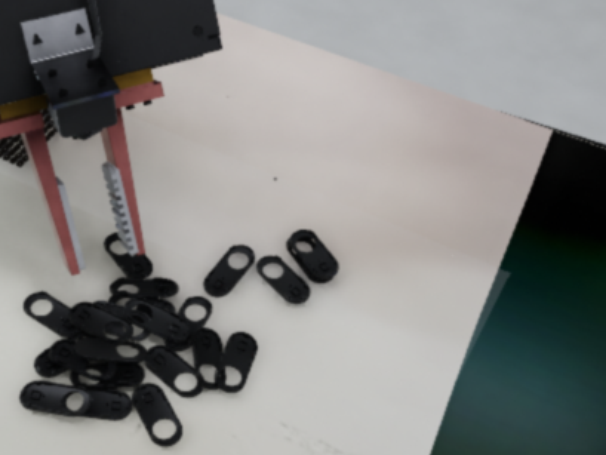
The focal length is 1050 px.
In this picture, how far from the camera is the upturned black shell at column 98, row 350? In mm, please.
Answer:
roughly 465 mm
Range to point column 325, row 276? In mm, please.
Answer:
roughly 505 mm
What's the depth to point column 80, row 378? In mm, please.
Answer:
roughly 464 mm
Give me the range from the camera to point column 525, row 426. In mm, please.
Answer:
roughly 468 mm
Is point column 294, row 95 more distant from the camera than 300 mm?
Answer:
yes
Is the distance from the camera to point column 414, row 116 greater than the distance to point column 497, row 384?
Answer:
yes
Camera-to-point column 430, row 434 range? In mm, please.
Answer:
roughly 460 mm
